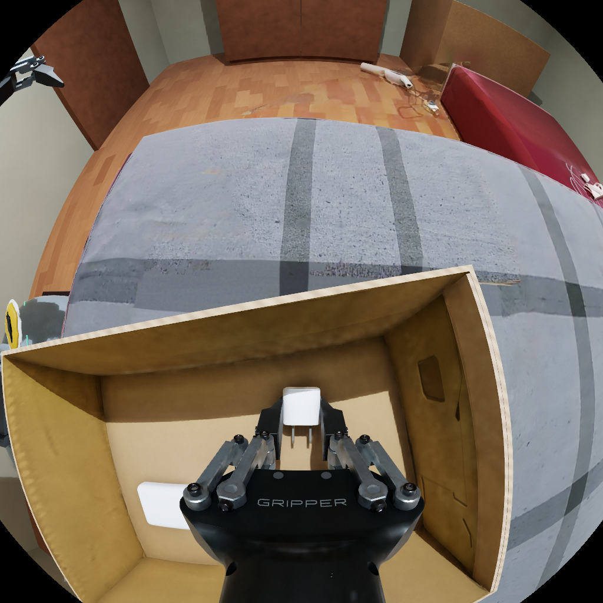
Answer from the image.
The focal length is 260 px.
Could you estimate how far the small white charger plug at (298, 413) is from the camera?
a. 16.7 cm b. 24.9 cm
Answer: a
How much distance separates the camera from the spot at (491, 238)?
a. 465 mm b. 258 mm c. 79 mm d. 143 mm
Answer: b
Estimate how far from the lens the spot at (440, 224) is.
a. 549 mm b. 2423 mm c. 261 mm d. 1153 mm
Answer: c
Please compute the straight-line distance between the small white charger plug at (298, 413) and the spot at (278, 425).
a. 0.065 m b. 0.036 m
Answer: b
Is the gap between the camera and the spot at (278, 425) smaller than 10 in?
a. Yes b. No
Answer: a
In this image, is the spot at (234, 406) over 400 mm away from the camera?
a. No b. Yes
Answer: a
